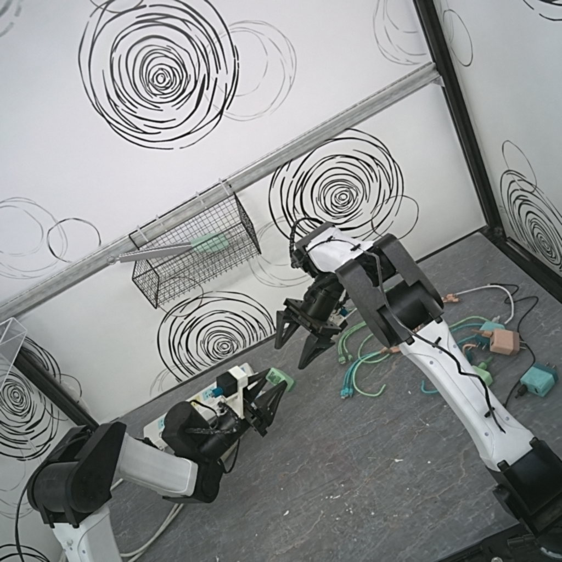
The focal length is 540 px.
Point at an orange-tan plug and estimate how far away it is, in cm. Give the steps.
Location: (510, 347)
Edges: (496, 352), (501, 329)
Size in pixels = sqrt((501 - 496)**2 + (352 - 329)**2) = 24 px
Real size ~ 4.4 cm
Depth = focal length * real size / size in pixels = 540 * 4.4 / 24 = 99.0 cm
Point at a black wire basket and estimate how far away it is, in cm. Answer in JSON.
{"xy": [247, 230], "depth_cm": 110.4}
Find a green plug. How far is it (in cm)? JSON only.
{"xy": [279, 375], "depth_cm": 101.8}
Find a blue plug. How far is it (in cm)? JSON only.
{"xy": [543, 375], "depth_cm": 90.4}
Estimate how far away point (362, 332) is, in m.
1.259
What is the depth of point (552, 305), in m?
1.045
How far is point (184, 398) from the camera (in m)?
1.390
